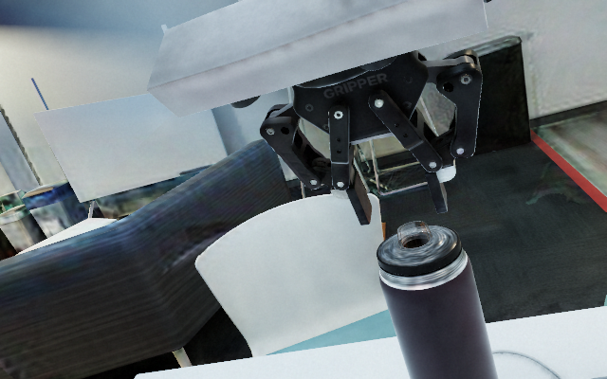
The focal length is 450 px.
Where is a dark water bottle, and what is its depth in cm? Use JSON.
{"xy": [445, 325], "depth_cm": 39.3}
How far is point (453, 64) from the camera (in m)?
0.25
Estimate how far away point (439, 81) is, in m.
0.25
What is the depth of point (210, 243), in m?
1.86
